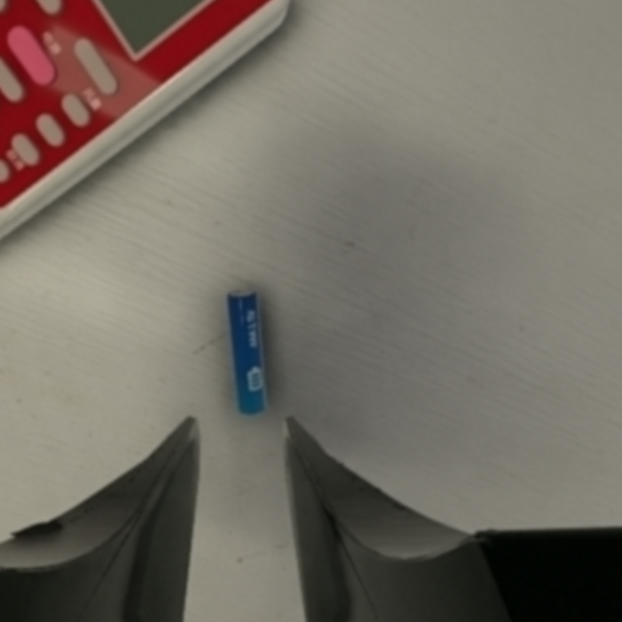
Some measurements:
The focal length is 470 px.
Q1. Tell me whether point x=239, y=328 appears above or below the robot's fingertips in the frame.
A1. above

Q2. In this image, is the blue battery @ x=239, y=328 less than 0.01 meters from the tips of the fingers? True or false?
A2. false

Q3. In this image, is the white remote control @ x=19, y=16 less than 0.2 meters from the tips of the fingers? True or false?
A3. true

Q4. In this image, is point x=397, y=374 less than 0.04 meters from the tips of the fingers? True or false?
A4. false

